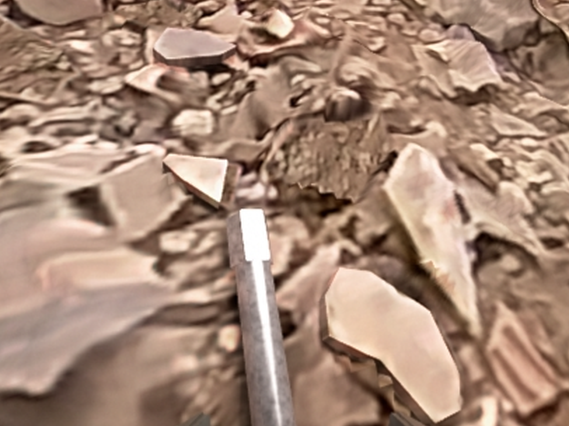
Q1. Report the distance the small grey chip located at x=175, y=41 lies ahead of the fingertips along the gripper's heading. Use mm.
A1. approximately 149 mm

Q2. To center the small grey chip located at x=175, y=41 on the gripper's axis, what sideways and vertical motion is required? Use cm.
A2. left 7.2 cm and up 10.1 cm

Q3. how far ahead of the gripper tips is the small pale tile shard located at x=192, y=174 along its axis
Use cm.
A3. approximately 8.5 cm

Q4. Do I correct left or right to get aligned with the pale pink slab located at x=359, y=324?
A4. right

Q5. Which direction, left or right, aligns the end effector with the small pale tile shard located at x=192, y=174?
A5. left

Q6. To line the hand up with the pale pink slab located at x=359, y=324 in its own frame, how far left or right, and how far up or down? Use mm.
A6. right 25 mm and down 12 mm

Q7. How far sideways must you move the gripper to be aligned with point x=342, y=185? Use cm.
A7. right 2.4 cm

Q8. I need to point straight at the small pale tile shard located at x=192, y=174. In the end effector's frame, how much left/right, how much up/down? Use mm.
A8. left 50 mm and up 39 mm

